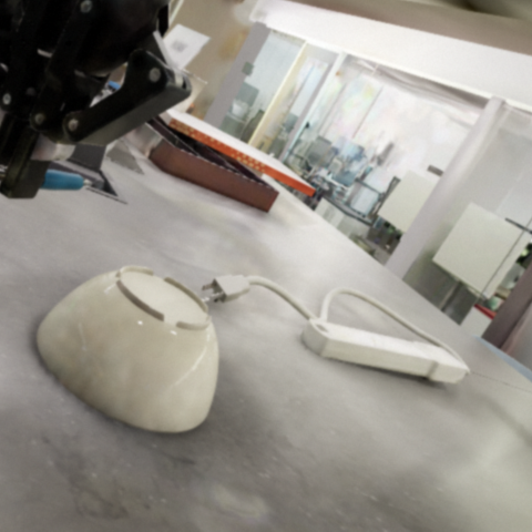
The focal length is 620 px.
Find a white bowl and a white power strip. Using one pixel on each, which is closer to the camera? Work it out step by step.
White bowl: pixel (125, 358), depth ~ 37.5 cm
White power strip: pixel (319, 333), depth ~ 66.1 cm
Comparison: 37.5 < 66.1
Closer: white bowl
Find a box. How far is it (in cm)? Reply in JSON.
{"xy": [293, 181], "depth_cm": 152.2}
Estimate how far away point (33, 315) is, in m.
0.439
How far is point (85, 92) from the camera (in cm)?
30.8
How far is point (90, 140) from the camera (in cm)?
29.6
